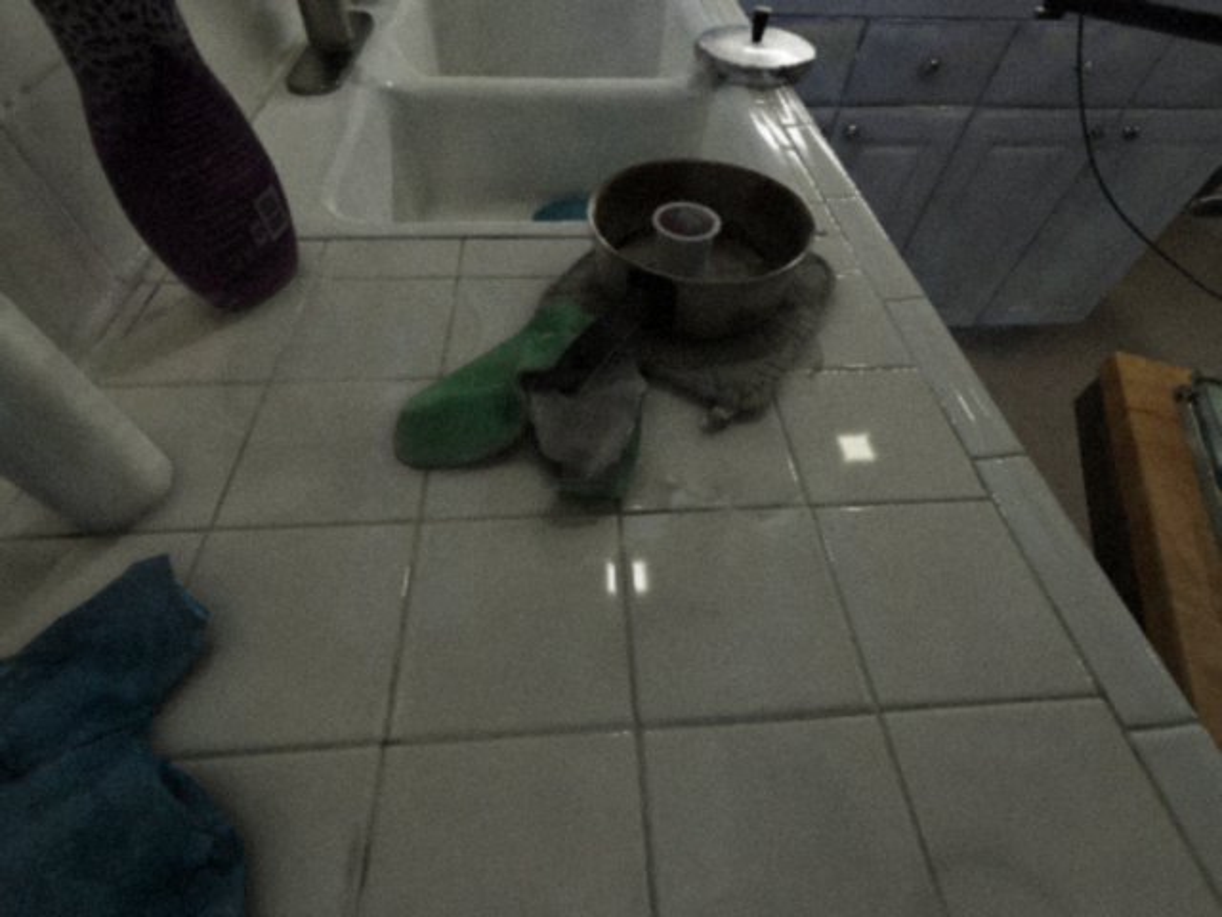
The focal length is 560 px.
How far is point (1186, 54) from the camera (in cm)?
115.8
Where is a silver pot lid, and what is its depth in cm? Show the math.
Pixel: (755, 50)
Opposite edges: (693, 46), (812, 46)
Span in the image = 812 - 693 = 119 px
Real span ≈ 15.4 cm
Depth = focal length × real span / span in the image = 560 × 15.4 / 119 = 72.5 cm
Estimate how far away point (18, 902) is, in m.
0.173
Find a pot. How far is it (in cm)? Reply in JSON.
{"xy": [629, 193], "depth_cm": 43.8}
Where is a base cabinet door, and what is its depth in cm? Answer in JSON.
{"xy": [1001, 149], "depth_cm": 129.0}
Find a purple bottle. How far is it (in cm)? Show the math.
Pixel: (210, 169)
Opposite edges: (103, 173), (238, 105)
Span in the image = √((238 - 103)² + (173 - 105)²) = 151 px
Real span ≈ 8.8 cm
Depth = focal length × real span / span in the image = 560 × 8.8 / 151 = 32.6 cm
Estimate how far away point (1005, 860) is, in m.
0.227
